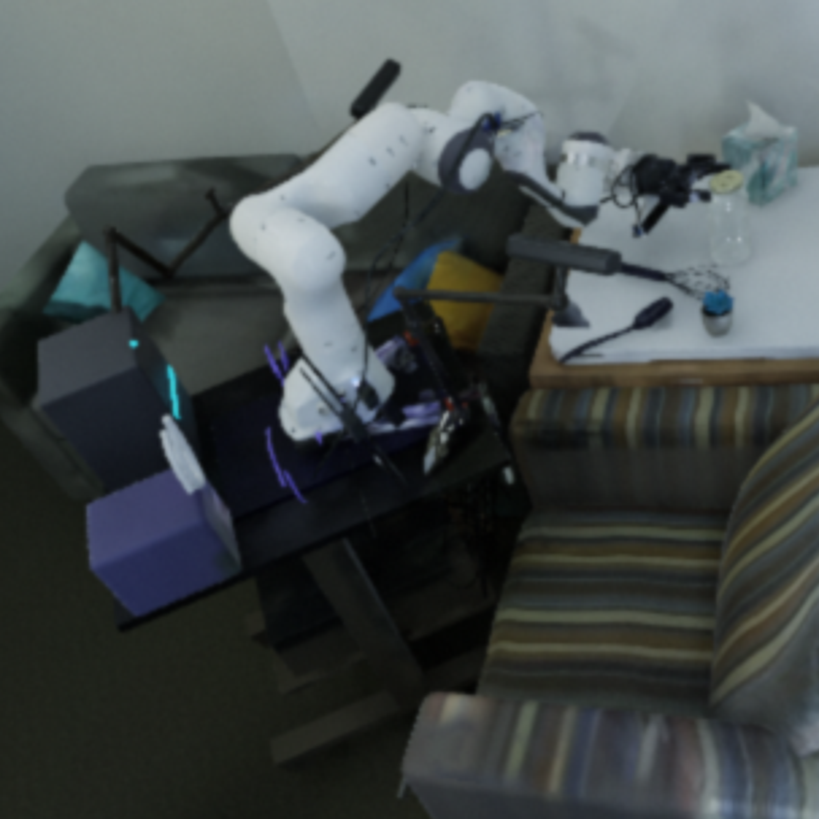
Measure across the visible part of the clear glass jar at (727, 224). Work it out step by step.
Actual size ≈ 14.5 cm
Edge pixels: (726, 194), (730, 264)
Size in pixels = sqrt((730 - 726)^2 + (264 - 194)^2) = 70 px
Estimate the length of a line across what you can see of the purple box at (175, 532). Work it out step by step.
Actual size ≈ 25.3 cm
Edge pixels: (91, 569), (228, 510)
Size in pixels = sqrt((228 - 91)^2 + (569 - 510)^2) = 149 px
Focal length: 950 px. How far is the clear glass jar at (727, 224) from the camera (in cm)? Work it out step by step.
Depth = focal length * actual size / size in pixels = 950 * 14.5 / 70 = 196.8 cm
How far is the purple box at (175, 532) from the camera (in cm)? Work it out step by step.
Depth = focal length * actual size / size in pixels = 950 * 25.3 / 149 = 161.3 cm
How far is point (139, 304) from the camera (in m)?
2.638
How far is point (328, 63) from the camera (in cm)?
242.3
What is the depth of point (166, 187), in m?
2.640
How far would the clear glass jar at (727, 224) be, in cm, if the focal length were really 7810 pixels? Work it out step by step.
Depth = focal length * actual size / size in pixels = 7810 * 14.5 / 70 = 1617.8 cm
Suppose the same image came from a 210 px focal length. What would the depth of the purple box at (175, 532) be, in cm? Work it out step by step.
Depth = focal length * actual size / size in pixels = 210 * 25.3 / 149 = 35.7 cm
